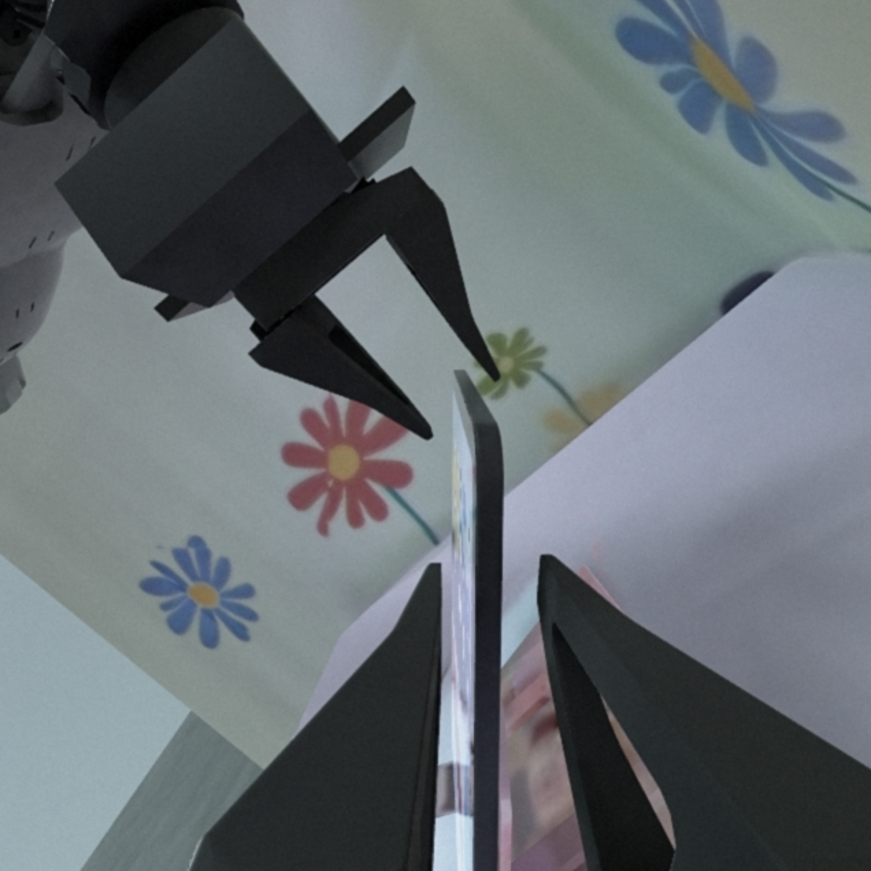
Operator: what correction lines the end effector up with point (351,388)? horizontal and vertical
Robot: left by 44 mm, up by 25 mm
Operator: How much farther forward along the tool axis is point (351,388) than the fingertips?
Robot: 66 mm
